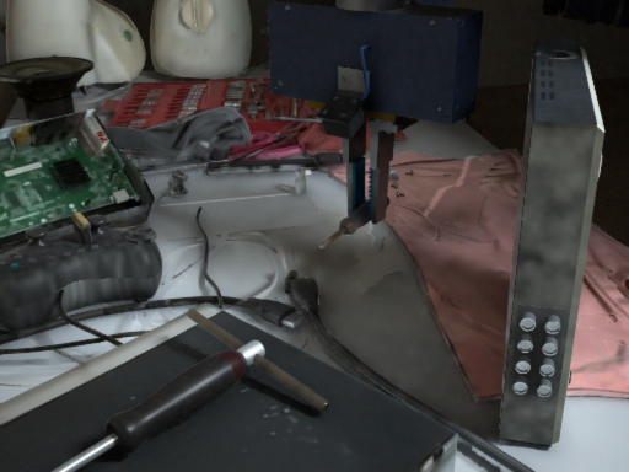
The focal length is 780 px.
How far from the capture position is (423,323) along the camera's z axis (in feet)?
1.949

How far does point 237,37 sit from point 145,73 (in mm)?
192

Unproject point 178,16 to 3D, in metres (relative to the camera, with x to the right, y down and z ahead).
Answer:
(-0.210, -0.340, 1.214)

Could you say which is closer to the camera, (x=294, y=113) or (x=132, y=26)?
(x=294, y=113)

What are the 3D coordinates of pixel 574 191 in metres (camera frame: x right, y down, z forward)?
(0.131, -0.023, 0.395)

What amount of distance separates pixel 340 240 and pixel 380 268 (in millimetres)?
66

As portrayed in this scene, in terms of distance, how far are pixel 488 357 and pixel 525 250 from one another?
0.503ft

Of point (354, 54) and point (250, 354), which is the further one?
point (354, 54)

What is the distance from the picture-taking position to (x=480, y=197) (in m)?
0.809

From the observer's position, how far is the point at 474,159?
35.93 inches

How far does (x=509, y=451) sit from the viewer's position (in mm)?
463

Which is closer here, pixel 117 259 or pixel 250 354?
pixel 250 354

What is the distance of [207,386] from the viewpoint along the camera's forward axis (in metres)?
0.408

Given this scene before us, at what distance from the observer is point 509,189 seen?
2.710 ft

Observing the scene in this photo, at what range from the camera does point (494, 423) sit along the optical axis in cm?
48.7

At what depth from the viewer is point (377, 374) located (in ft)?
1.720

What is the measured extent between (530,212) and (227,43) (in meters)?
0.916
